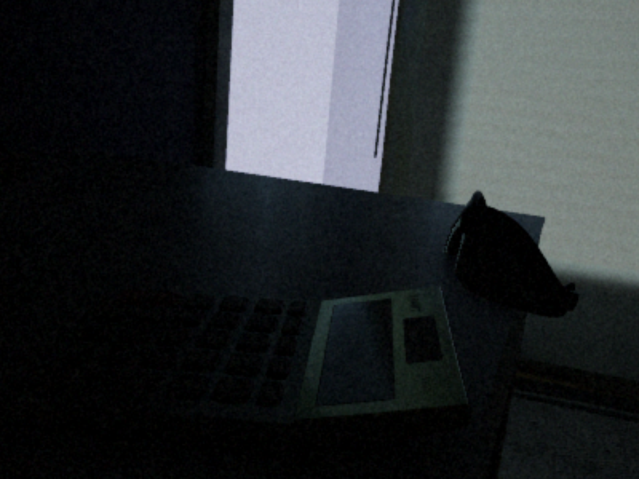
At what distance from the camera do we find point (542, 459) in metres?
1.58

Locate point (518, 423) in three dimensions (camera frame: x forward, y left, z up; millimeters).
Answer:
(1722, -492, -456)

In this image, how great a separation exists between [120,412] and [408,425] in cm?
8.3

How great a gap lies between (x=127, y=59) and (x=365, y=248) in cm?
49.0

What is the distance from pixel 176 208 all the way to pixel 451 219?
0.20 meters

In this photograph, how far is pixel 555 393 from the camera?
1895mm

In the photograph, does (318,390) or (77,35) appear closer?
(318,390)

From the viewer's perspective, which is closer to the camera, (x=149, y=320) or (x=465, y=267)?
(x=149, y=320)

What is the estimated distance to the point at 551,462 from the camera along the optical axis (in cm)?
156.8

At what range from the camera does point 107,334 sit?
0.24m

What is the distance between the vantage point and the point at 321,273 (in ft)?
1.23

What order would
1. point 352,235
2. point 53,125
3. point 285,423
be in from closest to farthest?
point 285,423 < point 352,235 < point 53,125

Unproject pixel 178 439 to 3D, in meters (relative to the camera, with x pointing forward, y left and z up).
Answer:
(0.204, 0.042, -0.059)

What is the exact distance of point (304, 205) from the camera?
0.53 meters

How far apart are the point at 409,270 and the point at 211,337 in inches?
6.84

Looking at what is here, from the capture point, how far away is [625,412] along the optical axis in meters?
1.82

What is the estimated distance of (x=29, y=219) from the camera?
17.11 inches
